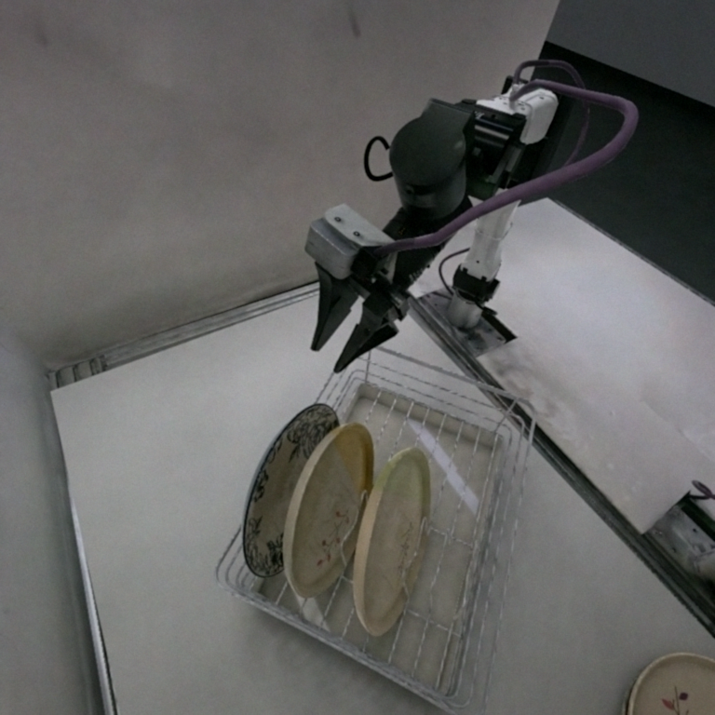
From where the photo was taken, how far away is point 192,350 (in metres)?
0.83

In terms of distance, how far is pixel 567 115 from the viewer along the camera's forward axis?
0.53m

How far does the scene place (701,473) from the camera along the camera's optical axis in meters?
0.73

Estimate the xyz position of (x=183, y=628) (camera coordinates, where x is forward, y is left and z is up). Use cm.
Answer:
(54.1, 23.0, -35.9)

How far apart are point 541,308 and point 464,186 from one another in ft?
2.41

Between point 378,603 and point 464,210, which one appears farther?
point 378,603

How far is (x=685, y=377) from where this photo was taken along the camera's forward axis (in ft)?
2.88

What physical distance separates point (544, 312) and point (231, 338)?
722mm

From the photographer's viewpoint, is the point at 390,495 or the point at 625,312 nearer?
the point at 390,495

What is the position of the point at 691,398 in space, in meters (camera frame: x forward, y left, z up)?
(0.841, -0.686, -0.085)

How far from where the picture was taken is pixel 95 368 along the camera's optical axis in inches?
31.95

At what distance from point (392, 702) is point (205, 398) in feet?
1.78

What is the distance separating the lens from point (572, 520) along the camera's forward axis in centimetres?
66.9

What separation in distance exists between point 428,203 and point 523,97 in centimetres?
25.5

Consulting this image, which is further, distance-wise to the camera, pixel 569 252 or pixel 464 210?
pixel 569 252

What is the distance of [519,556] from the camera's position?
2.063 feet

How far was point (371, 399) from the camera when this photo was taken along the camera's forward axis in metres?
0.77

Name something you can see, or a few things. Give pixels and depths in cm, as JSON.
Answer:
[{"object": "beige plate", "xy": [391, 521], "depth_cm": 48.2}]
